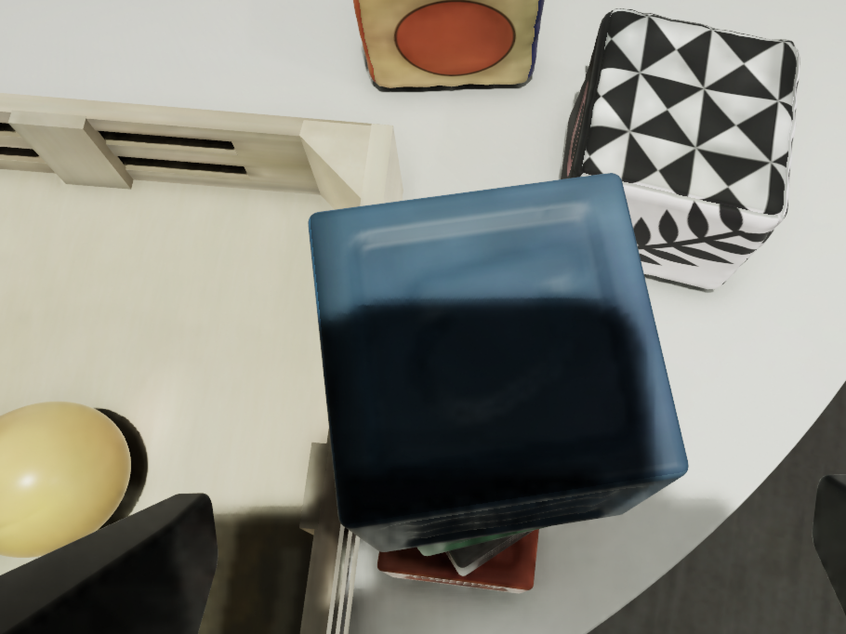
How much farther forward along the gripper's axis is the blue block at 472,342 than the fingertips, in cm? Approximately 2.5 cm
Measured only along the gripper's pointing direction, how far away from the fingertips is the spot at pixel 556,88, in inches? Approximately 12.4 in
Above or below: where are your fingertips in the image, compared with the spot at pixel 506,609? Above
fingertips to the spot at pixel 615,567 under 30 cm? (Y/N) Y
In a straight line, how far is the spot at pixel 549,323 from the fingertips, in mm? Approximately 34 mm
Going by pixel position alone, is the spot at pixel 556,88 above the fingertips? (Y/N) Y
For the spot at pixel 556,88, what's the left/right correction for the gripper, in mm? Right by 40 mm
